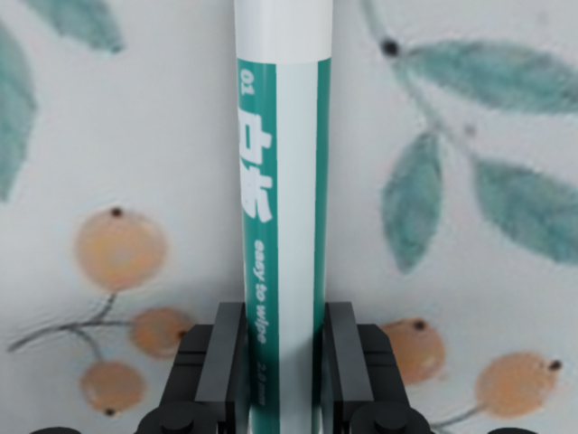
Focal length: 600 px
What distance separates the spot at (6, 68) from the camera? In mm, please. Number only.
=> 133
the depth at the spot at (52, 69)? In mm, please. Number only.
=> 133
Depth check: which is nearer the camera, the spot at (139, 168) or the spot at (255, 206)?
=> spot at (255, 206)
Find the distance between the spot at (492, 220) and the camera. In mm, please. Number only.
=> 147
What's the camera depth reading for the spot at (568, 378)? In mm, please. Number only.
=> 163
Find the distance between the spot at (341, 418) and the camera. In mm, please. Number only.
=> 100
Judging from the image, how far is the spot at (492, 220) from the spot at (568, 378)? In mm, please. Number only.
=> 52
